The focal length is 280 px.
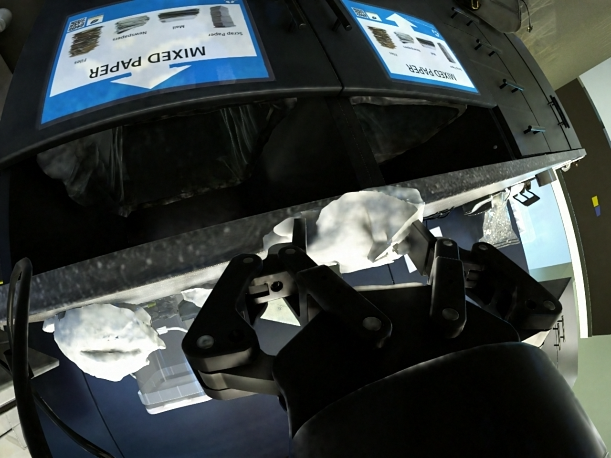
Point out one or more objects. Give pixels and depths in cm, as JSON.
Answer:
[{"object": "bin cabinet door", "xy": [386, 38], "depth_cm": 39.8}, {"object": "crumpled white paper", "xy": [114, 335], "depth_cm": 21.1}, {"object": "drawer", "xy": [533, 144], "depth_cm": 54.2}]

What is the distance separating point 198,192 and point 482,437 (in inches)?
27.31

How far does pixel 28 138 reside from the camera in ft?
0.592

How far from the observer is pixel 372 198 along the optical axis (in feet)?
0.460

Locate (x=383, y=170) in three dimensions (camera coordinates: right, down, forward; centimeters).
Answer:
(27.8, -20.9, 94.3)

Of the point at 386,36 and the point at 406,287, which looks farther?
the point at 386,36

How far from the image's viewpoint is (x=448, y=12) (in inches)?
23.36

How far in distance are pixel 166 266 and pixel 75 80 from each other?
0.852 feet

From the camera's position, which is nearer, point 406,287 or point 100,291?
point 406,287

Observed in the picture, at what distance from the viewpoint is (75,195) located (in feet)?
1.106

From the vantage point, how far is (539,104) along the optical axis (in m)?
0.692

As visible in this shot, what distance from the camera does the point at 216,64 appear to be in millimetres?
272

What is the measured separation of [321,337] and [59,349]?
0.989 m

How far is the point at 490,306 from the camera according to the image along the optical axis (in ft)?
0.348

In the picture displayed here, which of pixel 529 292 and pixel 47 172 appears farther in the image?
pixel 47 172

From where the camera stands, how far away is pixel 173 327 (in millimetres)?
517

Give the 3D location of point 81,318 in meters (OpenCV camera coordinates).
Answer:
(-0.207, 0.083, 0.185)

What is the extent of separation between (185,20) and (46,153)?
0.843 feet
